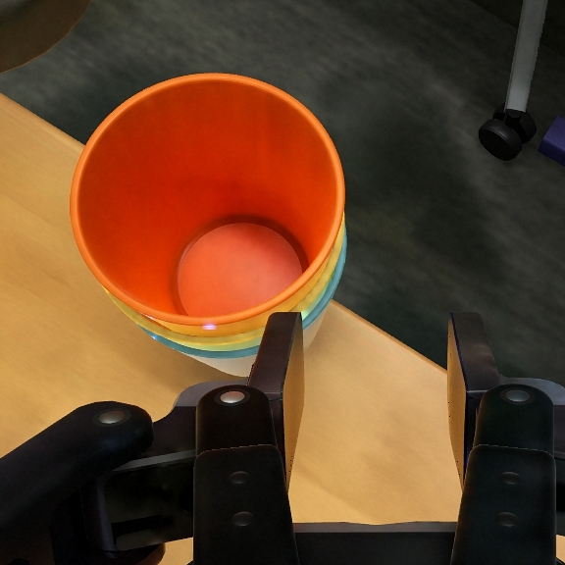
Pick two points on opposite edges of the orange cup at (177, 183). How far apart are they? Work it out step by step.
True span ≈ 7.8 cm
Endpoints: (91, 136), (326, 264)
Apparent span = √((326 − 91)² + (264 − 136)²) = 268 px
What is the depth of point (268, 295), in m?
0.32
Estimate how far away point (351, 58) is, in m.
1.25
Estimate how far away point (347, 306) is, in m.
1.14
